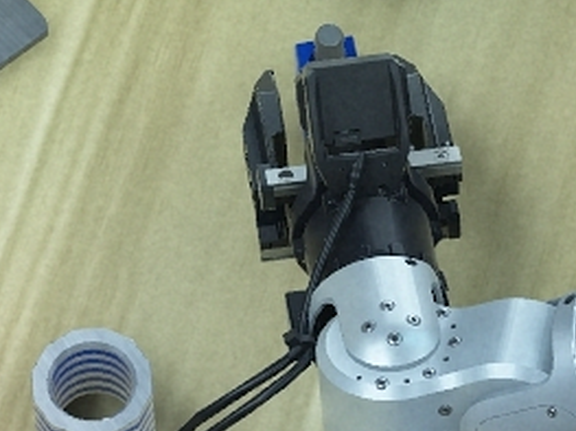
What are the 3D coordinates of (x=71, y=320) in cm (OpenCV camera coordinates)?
(-8.6, 4.2, 214.3)

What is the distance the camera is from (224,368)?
2132mm

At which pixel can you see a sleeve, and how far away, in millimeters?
(128,429), 2076 millimeters

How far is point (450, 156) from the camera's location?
207.5 cm

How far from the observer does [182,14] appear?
86.91 inches

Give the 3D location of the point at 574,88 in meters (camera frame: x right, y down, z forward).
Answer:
(0.116, -0.051, 2.188)

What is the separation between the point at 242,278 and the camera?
7.056ft

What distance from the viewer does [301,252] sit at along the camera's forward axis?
81.31 inches

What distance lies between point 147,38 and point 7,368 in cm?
15.9

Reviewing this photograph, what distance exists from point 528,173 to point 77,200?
0.181 m

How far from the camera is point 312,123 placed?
203.4 cm

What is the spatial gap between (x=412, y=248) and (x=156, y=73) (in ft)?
0.657

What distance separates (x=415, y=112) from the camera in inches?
82.83

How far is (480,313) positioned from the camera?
200.0 cm
